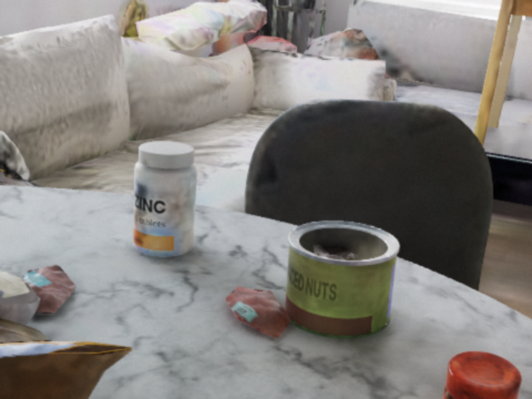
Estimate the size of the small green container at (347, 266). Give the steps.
Physical span ≈ 8.1 cm
Edge pixels: (287, 277), (393, 282)
Span in pixels = √((393 − 287)² + (282 − 277)²) = 106 px
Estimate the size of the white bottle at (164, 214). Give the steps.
Physical span ≈ 10.3 cm
Edge pixels: (163, 256), (166, 140)
Span in pixels = √((166 − 163)² + (256 − 140)²) = 116 px
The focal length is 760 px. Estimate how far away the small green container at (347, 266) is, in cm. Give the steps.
Depth = focal length × physical span ÷ span in pixels = 760 × 8.1 ÷ 106 = 58.1 cm
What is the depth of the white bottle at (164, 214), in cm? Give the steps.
Depth = focal length × physical span ÷ span in pixels = 760 × 10.3 ÷ 116 = 67.5 cm
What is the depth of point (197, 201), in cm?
193.6
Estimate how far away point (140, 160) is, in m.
0.655
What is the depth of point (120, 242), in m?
0.695
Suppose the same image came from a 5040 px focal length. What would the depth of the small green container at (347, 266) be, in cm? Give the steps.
Depth = focal length × physical span ÷ span in pixels = 5040 × 8.1 ÷ 106 = 385.1 cm
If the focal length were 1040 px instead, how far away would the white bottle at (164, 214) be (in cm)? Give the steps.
Depth = focal length × physical span ÷ span in pixels = 1040 × 10.3 ÷ 116 = 92.3 cm
